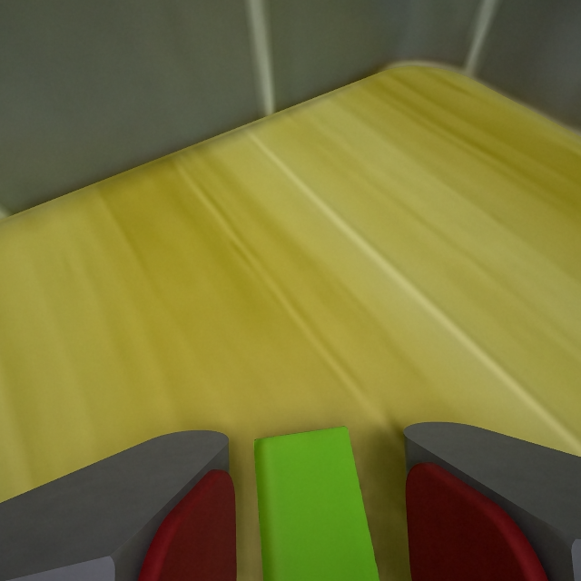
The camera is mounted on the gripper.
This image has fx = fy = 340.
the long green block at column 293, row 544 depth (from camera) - 3.4 inches.
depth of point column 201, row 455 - 2.6 inches.
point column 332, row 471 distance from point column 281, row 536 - 0.8 inches.
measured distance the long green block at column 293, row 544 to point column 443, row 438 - 1.9 inches.
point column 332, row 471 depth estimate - 3.8 inches.
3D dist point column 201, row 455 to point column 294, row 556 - 1.7 inches.
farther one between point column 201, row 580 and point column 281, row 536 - Point column 281, row 536.
